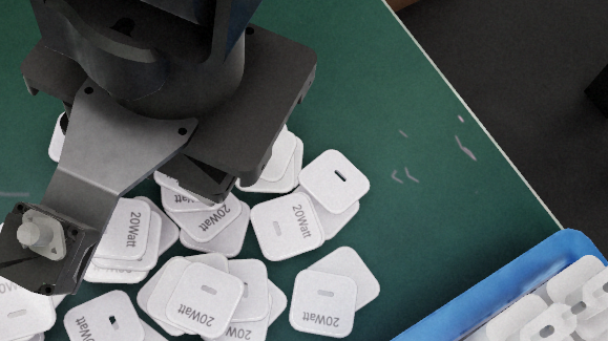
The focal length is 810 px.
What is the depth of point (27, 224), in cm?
25.5
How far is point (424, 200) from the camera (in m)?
0.431
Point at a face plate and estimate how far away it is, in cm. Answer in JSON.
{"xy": [339, 220], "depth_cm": 41.7}
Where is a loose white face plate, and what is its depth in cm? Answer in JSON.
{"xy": [305, 232], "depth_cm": 40.8}
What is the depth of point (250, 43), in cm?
32.9
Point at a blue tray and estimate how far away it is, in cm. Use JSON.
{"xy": [486, 299], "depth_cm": 38.1}
